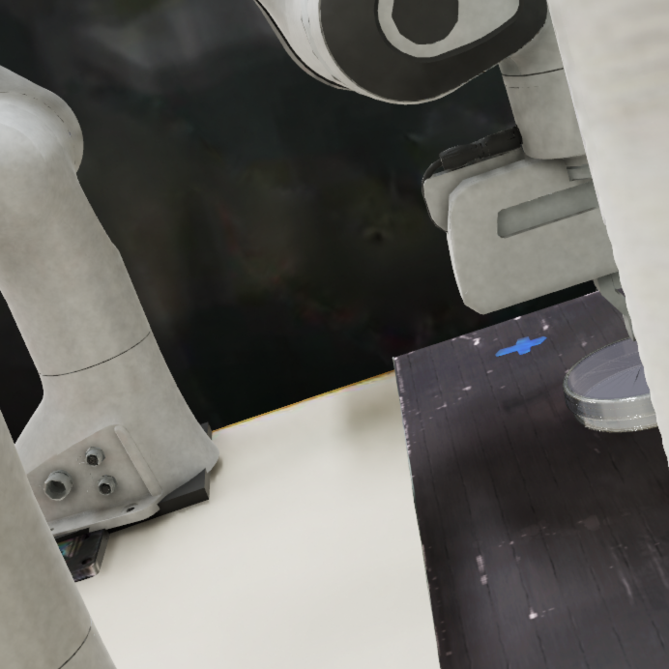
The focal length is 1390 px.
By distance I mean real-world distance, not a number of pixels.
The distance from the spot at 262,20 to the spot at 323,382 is 0.40m.
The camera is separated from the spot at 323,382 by 1.58m.
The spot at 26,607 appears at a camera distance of 0.73m.
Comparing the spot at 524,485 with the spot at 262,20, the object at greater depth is the spot at 262,20.
